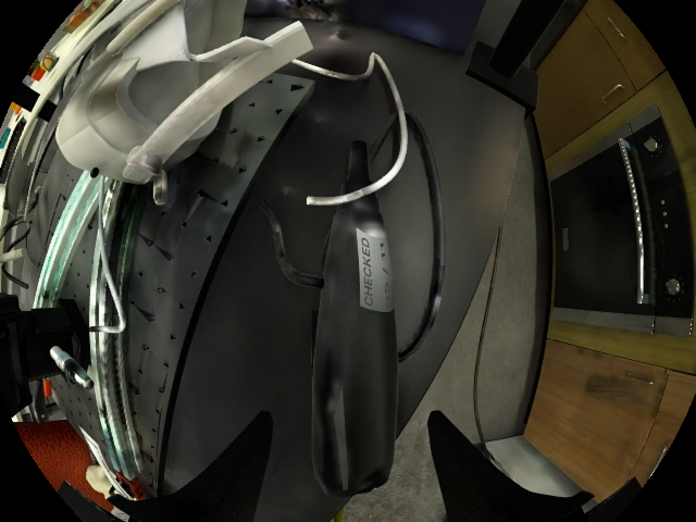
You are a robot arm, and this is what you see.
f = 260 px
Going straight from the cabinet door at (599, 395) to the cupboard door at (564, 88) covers 44in.
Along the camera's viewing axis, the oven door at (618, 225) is 17in out.
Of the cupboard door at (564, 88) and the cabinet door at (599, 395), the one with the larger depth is the cupboard door.
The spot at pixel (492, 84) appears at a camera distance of 6in.
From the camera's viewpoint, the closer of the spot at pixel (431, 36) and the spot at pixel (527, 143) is the spot at pixel (431, 36).
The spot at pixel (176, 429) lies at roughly 6in from the camera.
